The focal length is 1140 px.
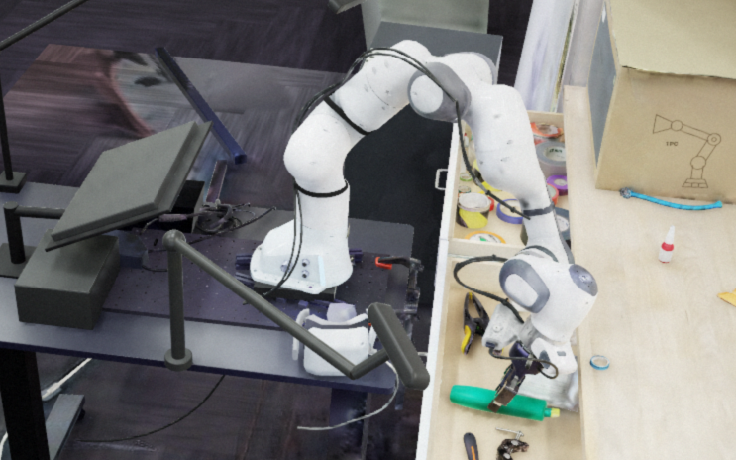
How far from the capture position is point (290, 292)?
2466mm

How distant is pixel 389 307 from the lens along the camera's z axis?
176.8 centimetres

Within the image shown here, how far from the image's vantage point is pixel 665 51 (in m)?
2.662

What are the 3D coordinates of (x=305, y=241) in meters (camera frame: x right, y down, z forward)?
(-0.133, 0.024, 2.432)

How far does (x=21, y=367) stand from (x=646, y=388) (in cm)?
148.0

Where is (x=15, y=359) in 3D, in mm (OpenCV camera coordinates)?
(-845, 310, 2738)

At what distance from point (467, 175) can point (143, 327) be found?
106.3cm

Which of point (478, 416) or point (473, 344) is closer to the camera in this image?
point (478, 416)

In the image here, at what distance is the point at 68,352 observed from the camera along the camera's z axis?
2.344 metres

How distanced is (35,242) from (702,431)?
1524 mm

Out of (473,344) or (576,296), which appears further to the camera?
(473,344)

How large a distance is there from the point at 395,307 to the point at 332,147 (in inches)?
17.52

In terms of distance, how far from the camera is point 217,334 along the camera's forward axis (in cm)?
240.8

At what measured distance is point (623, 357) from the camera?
7.373 ft

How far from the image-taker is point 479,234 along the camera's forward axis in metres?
2.811

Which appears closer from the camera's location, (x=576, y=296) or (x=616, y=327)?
(x=576, y=296)

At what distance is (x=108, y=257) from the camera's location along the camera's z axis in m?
2.444
